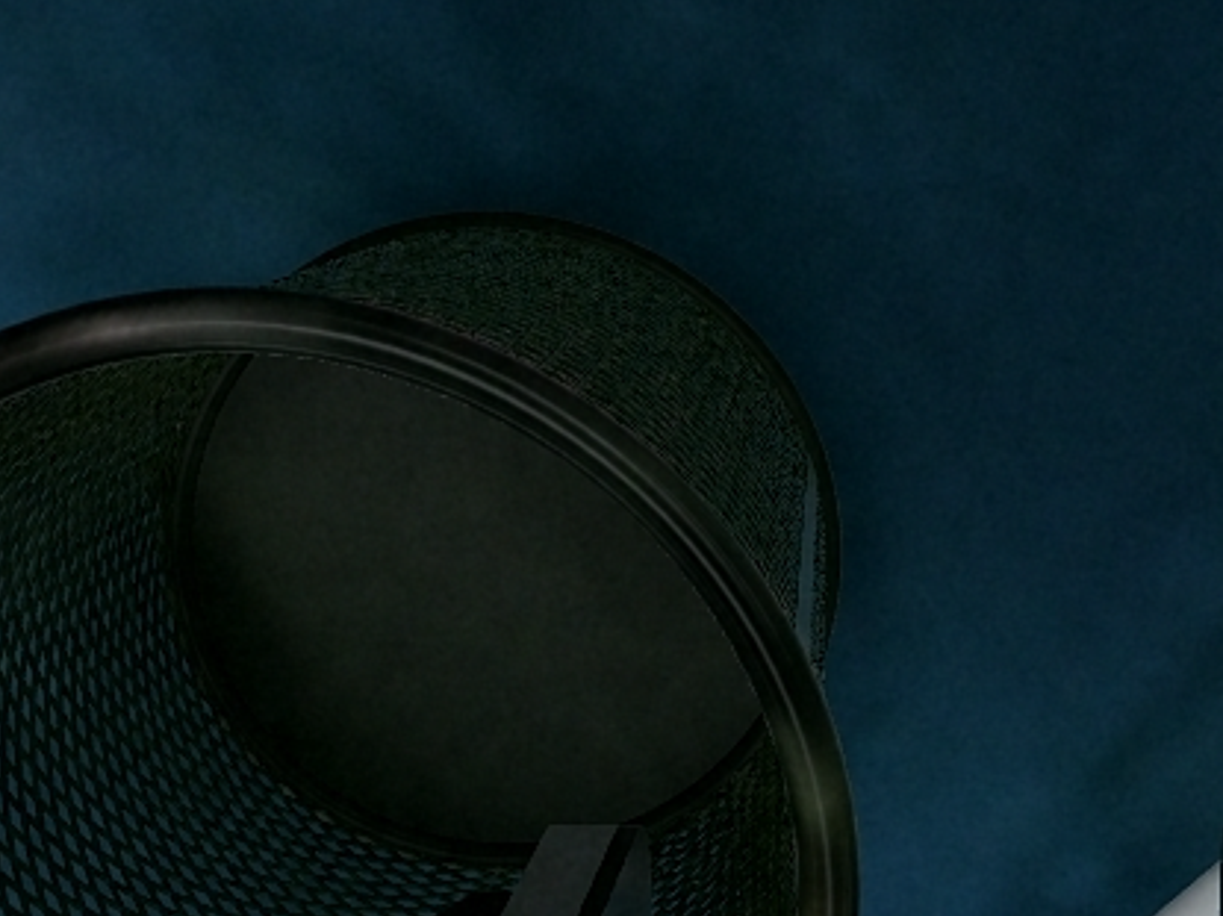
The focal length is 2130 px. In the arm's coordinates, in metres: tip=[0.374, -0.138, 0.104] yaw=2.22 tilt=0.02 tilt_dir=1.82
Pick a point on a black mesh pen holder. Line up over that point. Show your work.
Black mesh pen holder: at (381, 437)
Where the gripper would land: (919, 596)
Error right in the image ≈ -0.061 m
Error up in the image ≈ 0.020 m
Image right, in the arm's axes = (cos(yaw), sin(yaw)) = (cos(2.22), sin(2.22)) = (-0.605, 0.797)
Image up, in the arm's axes = (-sin(yaw), cos(yaw)) = (-0.797, -0.605)
Move = error right × image right + error up × image up = -0.061 × (-0.605, 0.797) + 0.020 × (-0.797, -0.605) = (0.021, -0.061) m
Goal = tip + move = (0.374, -0.138) + (0.021, -0.061) = (0.395, -0.199) m
Distance to move = √(0.021² + (-0.061)²) = 0.065 m
Lined up before the move (within 0.02 m)? 0.065 ≥ 0.02, so no
